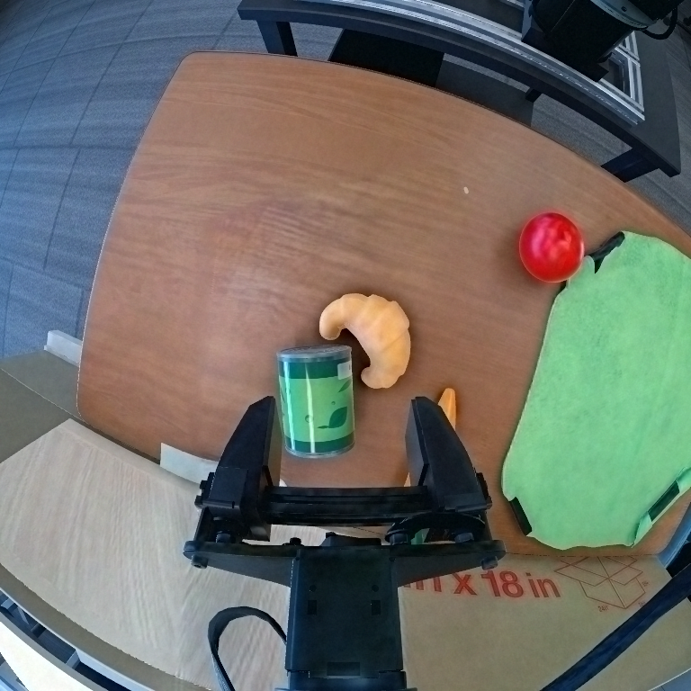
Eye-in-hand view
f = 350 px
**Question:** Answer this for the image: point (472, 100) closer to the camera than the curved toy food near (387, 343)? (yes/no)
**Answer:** No

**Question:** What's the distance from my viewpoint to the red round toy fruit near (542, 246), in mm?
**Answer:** About 180 millimeters.

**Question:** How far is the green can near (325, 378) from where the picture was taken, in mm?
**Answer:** Approximately 187 millimeters.

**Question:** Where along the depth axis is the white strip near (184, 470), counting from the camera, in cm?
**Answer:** About 23.7 centimeters from the camera.

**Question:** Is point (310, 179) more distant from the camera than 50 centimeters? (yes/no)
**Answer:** No

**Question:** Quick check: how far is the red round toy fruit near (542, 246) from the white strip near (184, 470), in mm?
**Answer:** About 295 millimeters, straight-line.

